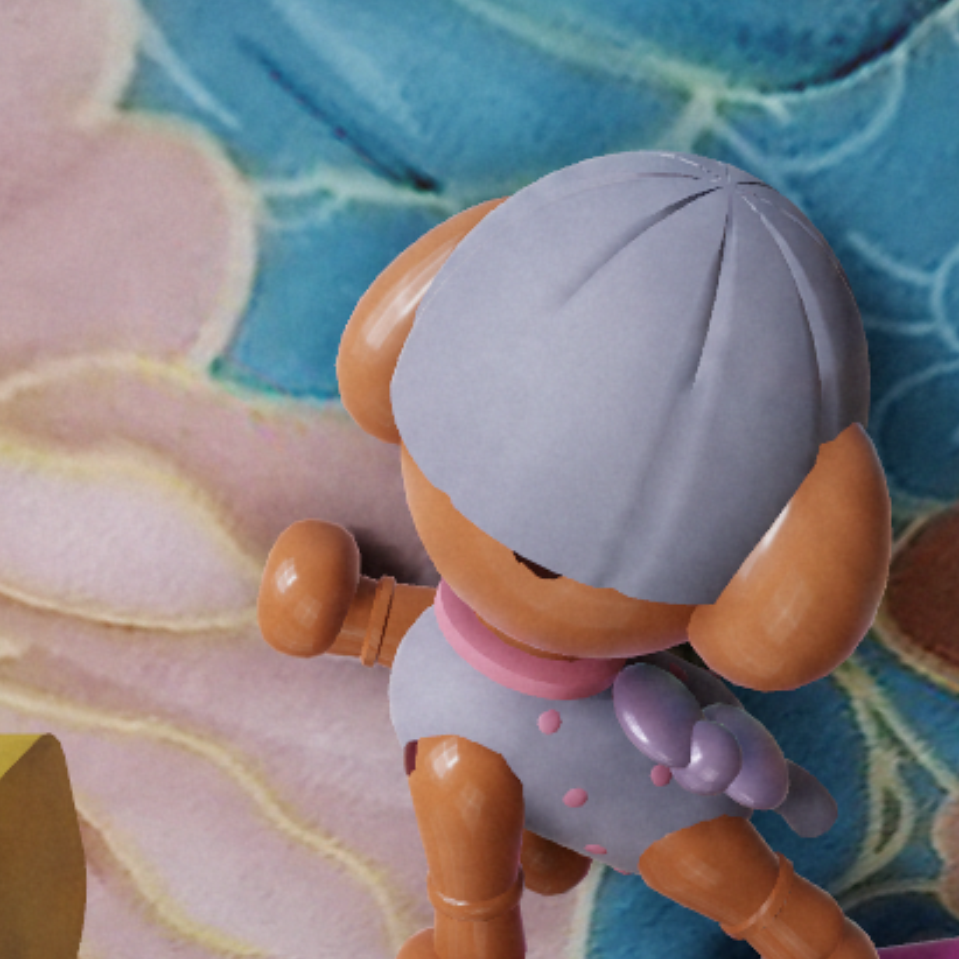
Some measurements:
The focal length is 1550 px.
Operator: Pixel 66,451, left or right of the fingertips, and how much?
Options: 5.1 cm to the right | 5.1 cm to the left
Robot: 5.1 cm to the left
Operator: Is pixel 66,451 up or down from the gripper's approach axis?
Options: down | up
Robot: down
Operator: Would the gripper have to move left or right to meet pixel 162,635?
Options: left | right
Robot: left
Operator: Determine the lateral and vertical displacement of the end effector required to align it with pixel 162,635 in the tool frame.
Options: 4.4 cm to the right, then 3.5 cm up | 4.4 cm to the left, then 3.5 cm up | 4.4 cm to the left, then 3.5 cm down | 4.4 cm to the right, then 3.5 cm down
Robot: 4.4 cm to the left, then 3.5 cm down
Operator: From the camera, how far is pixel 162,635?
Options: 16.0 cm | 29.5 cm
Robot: 16.0 cm
